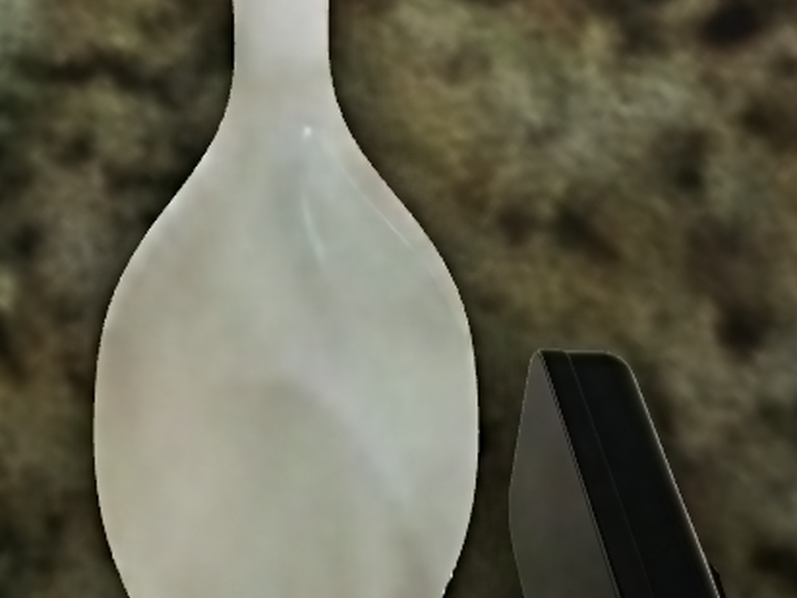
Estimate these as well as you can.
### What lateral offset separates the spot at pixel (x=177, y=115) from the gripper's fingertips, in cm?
left 0.6

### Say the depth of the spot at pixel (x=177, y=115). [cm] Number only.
11.8

